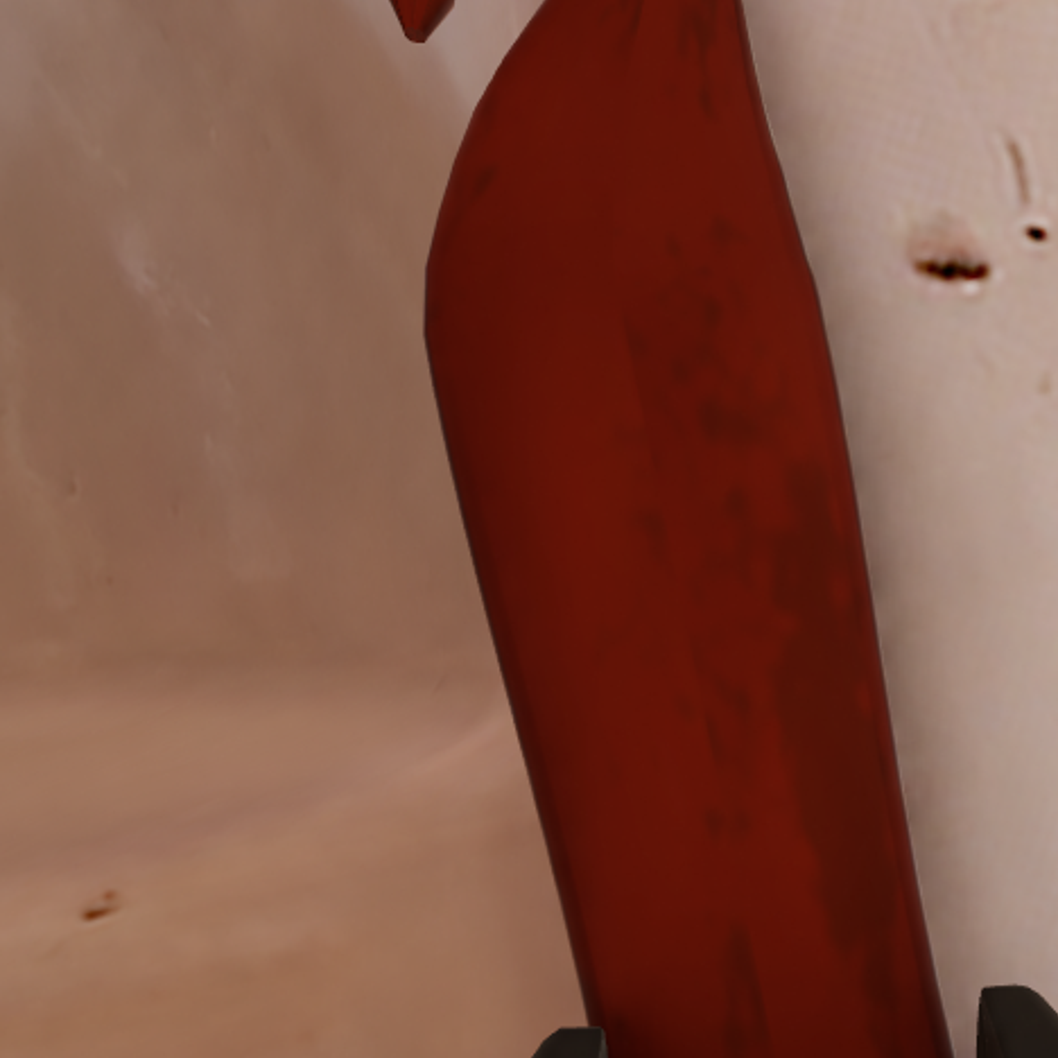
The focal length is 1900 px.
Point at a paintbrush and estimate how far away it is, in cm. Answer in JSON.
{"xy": [747, 566], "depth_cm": 11.7}
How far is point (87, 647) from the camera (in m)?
0.359
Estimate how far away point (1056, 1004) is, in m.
0.146
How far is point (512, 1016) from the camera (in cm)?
23.3
